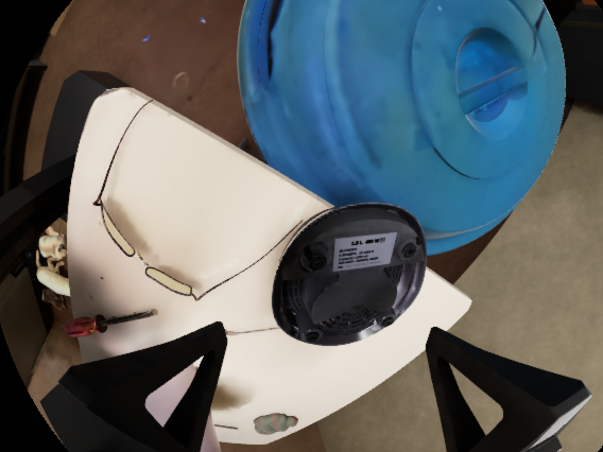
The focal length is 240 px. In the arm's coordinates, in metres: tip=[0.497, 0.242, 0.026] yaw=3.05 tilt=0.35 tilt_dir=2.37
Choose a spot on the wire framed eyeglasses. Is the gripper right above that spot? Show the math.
Wire framed eyeglasses: pixel (156, 277)
Where the gripper would land: (291, 218)
Error right in the picture ≈ -0.134 m
Error up in the picture ≈ -0.034 m
Picture right, in the arm's axes = (cos(yaw), sin(yaw)) = (cos(3.05), sin(3.05)) = (-0.996, 0.091)
Picture up, in the arm's axes = (-sin(yaw), cos(yaw)) = (-0.091, -0.996)
Move = error right · picture right + error up · picture up = -0.134 · (-0.996, 0.091) + (-0.034) · (-0.091, -0.996) = (0.137, 0.022) m
New position = tip + move = (0.497, 0.242) + (0.137, 0.022) = (0.634, 0.264) m
Distance to move = √(0.137² + 0.022²) = 0.139 m
Lined up (within 0.02 m)? 0.139 ≥ 0.02, so no
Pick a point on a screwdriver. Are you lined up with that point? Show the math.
Screwdriver: pixel (83, 324)
Where the gripper would land: (291, 218)
Error right in the picture ≈ -0.303 m
Error up in the picture ≈ -0.106 m
Picture right, in the arm's axes = (cos(yaw), sin(yaw)) = (cos(3.05), sin(3.05)) = (-0.996, 0.091)
Picture up, in the arm's axes = (-sin(yaw), cos(yaw)) = (-0.091, -0.996)
Move = error right · picture right + error up · picture up = -0.303 · (-0.996, 0.091) + (-0.106) · (-0.091, -0.996) = (0.311, 0.078) m
New position = tip + move = (0.497, 0.242) + (0.311, 0.078) = (0.808, 0.320) m
Distance to move = √(0.311² + 0.078²) = 0.321 m
Lined up (within 0.02 m)? 0.321 ≥ 0.02, so no
